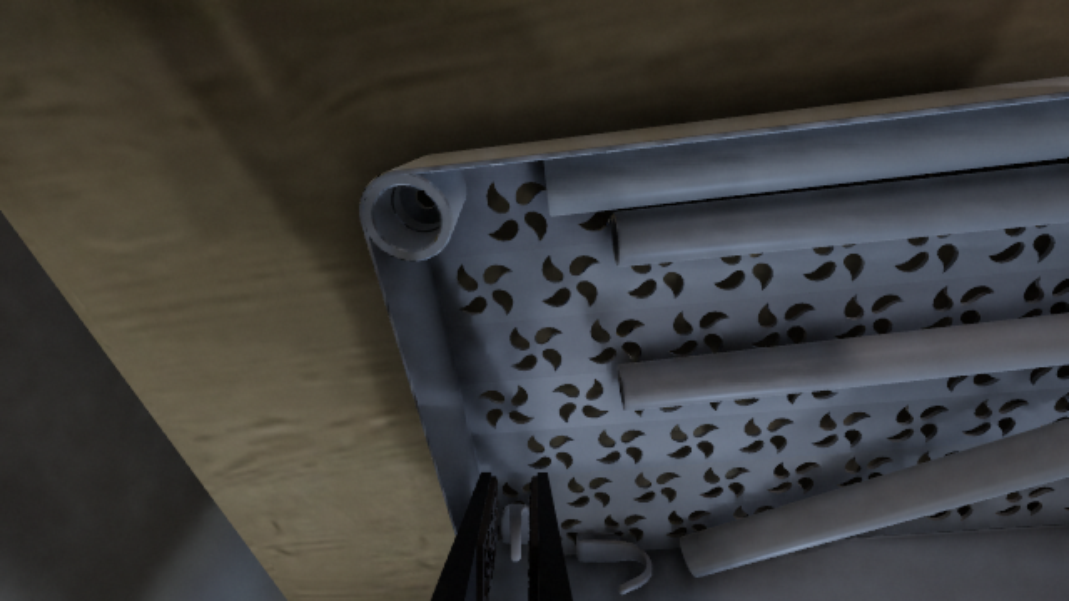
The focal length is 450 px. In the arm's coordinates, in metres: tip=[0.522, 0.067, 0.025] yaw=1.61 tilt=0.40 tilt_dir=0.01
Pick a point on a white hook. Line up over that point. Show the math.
White hook: pixel (585, 548)
Where the gripper would land: (516, 469)
Offset right in the picture ≈ 0.031 m
Offset up in the picture ≈ -0.043 m
Picture right, in the arm's axes = (cos(yaw), sin(yaw)) = (cos(1.61), sin(1.61)) = (-0.039, 0.999)
Picture up, in the arm's axes = (-sin(yaw), cos(yaw)) = (-0.999, -0.039)
Move = offset right * picture right + offset up * picture up = 0.031 * (-0.039, 0.999) + (-0.043) * (-0.999, -0.039) = (0.042, 0.033) m
Target = tip + move = (0.522, 0.067) + (0.042, 0.033) = (0.564, 0.100) m
Distance to move = sqrt(0.042^2 + 0.033^2) = 0.053 m
Lined up before moving (within 0.02 m)? 0.053 >= 0.02, so no
